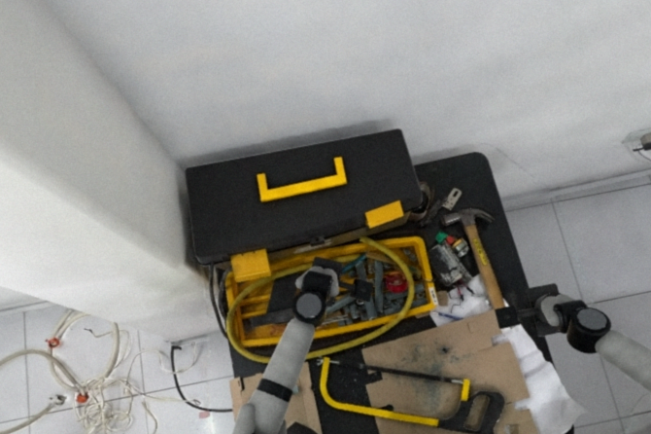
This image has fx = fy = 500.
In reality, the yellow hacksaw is 11 centimeters wide.
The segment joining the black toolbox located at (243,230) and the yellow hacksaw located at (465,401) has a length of 65 centimeters.
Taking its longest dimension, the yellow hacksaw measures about 43 centimeters.
